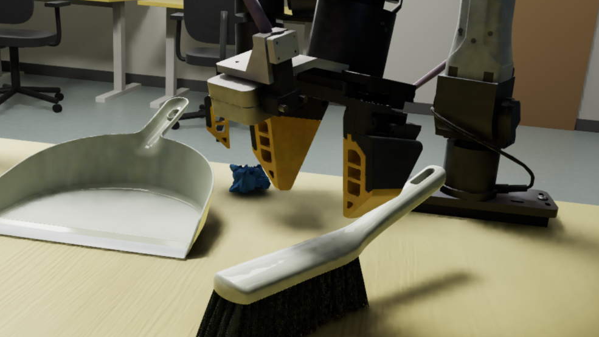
**Question:** Can you estimate how far the small white broom at [273, 284] is from the grey dustpan at [97, 207]?
**Answer:** Somewhere around 0.311 meters.

**Question:** distance the blue crumpled paper at [253, 179] and the spot at [522, 275]
**Answer:** The distance is about 0.319 meters.

**Question:** Of the blue crumpled paper at [253, 179] and the small white broom at [273, 284], which sits deeper in the scene?
**Answer:** The blue crumpled paper lies farther out.

**Question:** Find the depth of the spot at [461, 325].
**Answer:** Estimated at 0.492 meters.

